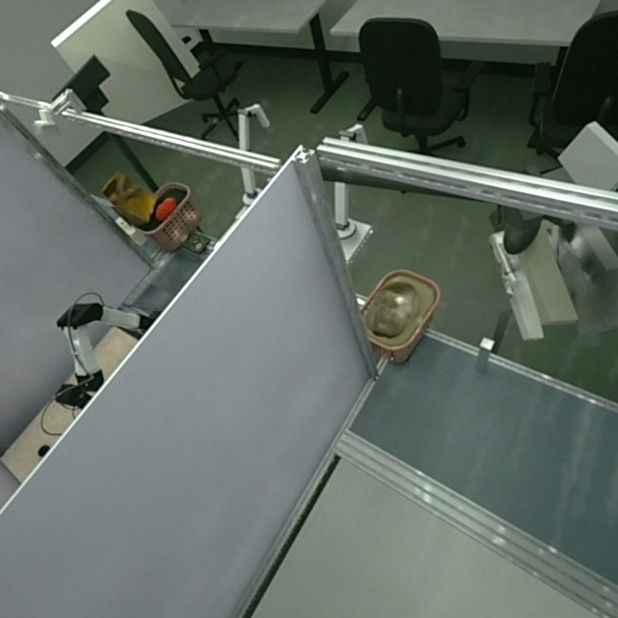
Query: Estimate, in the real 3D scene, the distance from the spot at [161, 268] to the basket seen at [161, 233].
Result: Around 0.18m
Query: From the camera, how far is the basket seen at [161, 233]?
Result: Around 1.93m
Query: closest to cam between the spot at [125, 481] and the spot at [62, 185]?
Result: The spot at [125, 481]
